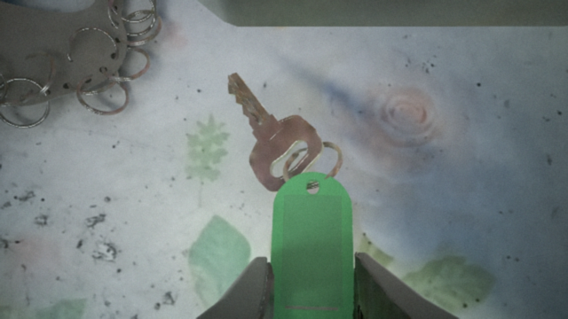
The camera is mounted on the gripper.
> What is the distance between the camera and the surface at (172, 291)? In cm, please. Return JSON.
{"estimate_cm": 20.5}
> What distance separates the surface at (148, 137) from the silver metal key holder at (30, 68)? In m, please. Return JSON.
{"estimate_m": 0.064}
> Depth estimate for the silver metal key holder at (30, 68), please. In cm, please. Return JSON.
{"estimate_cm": 20.9}
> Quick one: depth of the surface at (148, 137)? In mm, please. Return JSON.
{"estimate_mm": 220}
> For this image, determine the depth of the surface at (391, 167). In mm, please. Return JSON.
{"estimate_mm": 233}
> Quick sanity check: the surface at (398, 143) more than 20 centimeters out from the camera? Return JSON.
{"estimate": true}
